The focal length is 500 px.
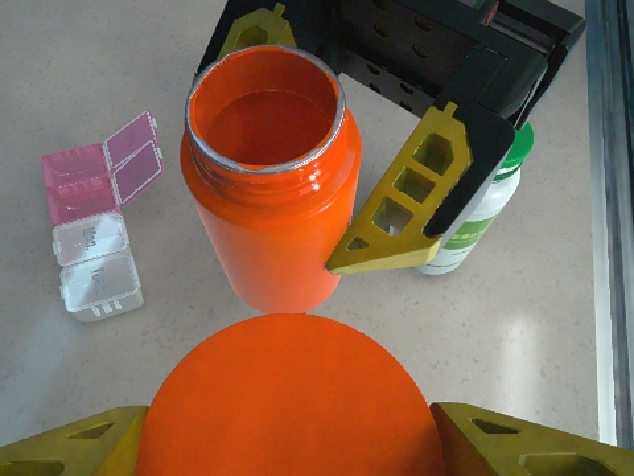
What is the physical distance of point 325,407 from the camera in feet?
0.28

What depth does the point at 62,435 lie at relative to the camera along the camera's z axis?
7.4cm

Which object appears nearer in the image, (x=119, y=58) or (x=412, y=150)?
(x=412, y=150)

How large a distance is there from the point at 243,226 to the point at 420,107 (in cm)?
10.9

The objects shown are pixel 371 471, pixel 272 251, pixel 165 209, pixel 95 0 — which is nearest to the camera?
pixel 371 471

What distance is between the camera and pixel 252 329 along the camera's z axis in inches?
3.66

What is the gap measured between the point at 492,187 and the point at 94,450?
22.0cm

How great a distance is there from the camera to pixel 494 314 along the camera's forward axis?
0.31 metres

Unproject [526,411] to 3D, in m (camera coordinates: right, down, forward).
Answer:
(0.114, 0.095, 0.284)

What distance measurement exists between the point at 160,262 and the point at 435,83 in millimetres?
194

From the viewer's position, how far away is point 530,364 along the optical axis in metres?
0.30

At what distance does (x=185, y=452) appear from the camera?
3.19 inches

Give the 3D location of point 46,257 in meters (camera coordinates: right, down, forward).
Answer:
(-0.166, 0.012, 0.299)

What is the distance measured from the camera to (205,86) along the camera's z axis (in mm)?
132

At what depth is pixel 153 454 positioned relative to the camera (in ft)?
0.27

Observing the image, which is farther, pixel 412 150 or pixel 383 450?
pixel 412 150

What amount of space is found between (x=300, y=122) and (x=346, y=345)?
0.330 ft
